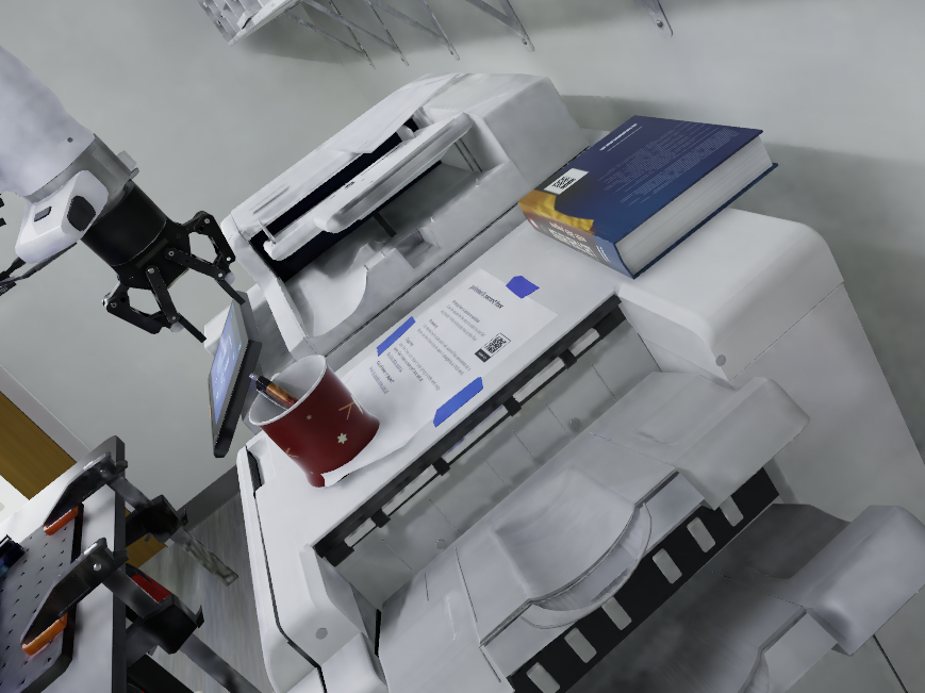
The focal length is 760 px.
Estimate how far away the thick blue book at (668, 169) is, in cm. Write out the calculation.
True size ≈ 20.3 cm
Opposite edges: (568, 246), (728, 125)
Size in pixels = √((728 − 568)² + (246 − 125)²) = 201 px
Distance from the camera = focal length × true size / size in pixels = 760 × 20.3 / 201 = 76.8 cm
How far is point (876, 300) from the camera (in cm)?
96.7
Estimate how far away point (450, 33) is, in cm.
163.6
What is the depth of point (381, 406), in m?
0.800
